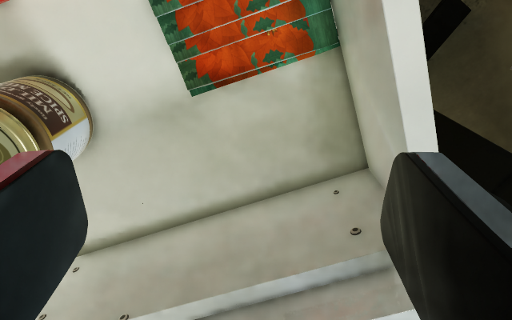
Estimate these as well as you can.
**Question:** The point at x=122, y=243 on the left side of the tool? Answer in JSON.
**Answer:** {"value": true}

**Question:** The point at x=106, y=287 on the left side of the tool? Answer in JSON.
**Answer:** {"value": true}

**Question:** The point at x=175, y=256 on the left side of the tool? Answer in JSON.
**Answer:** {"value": true}

